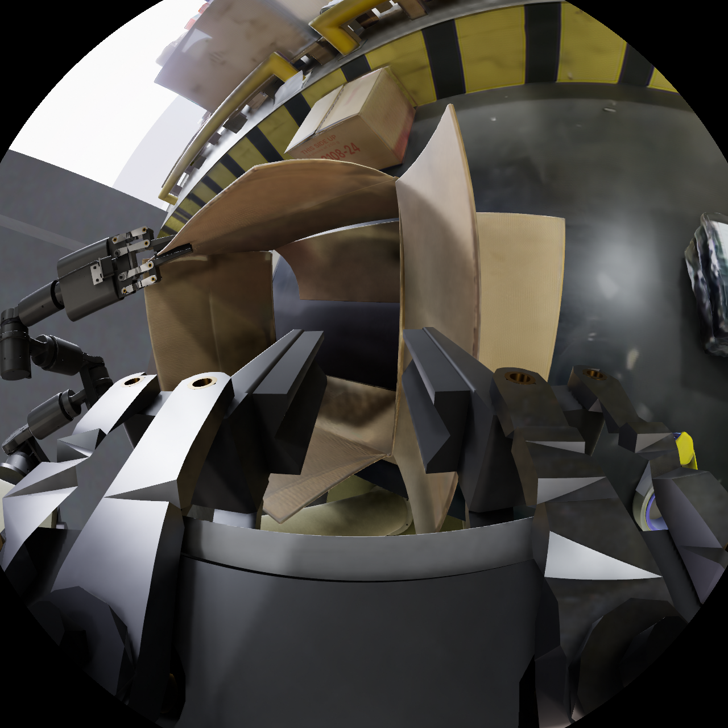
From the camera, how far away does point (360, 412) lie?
0.42 meters

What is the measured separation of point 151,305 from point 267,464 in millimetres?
553

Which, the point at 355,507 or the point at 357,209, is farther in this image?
the point at 355,507

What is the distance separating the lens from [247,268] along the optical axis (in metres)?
0.58

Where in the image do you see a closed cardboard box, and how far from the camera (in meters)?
(362,108), 0.510 meters

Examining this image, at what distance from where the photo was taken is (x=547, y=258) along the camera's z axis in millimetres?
297

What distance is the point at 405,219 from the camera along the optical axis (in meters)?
0.22

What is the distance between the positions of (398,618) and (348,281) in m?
0.59

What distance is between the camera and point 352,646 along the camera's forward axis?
0.043 ft

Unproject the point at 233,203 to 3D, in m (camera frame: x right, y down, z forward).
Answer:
(-0.115, -0.140, 0.206)

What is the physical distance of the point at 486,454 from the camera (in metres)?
0.05

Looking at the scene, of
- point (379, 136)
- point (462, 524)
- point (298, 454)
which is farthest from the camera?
point (462, 524)

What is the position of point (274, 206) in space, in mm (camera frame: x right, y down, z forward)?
(-98, -171, 270)

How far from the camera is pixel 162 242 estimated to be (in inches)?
11.60

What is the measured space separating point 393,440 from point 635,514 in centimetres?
38.1

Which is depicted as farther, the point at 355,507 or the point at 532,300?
the point at 355,507

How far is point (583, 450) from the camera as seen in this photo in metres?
0.03

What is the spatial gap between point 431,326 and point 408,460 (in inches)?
5.13
